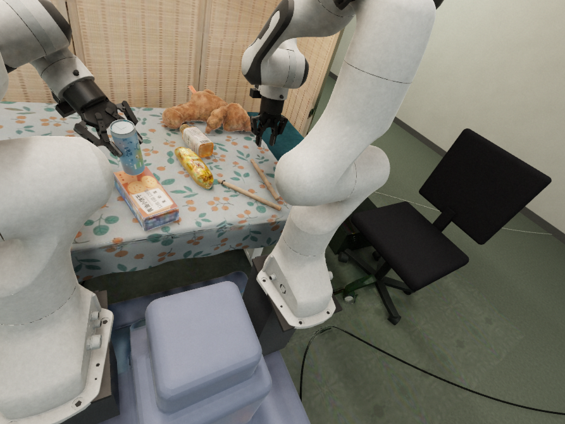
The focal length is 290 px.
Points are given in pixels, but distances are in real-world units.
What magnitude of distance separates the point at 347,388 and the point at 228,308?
3.246 ft

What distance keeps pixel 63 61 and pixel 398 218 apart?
1530 mm

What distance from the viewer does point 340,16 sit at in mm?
535

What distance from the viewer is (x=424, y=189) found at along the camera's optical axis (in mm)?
1664

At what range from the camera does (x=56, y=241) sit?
0.358m

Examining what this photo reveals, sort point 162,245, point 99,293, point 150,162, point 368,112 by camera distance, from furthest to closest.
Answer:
point 150,162 > point 162,245 > point 99,293 > point 368,112

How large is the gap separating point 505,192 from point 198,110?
1.445m

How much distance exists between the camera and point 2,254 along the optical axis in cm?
36.6

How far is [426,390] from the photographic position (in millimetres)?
1415

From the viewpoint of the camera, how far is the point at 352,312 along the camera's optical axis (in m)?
1.628

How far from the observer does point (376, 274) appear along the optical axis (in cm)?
173.6

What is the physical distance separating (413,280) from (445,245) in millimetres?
389

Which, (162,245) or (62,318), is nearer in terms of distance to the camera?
(62,318)

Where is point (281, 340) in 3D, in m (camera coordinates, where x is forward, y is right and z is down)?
(0.945, -0.002, 0.417)

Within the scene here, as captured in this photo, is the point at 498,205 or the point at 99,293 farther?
the point at 498,205

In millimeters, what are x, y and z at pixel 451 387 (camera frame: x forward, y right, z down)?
(1461, 850, 881)

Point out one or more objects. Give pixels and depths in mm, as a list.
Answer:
- golden snack packet [195, 167]: 932 mm
- office chair [486, 189]: 1395 mm
- wooden stick [221, 181]: 955 mm
- blue can [134, 158]: 718 mm
- drink bottle [190, 133]: 1036 mm
- brown plush toy [236, 117]: 1182 mm

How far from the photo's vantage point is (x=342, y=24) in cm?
56.0
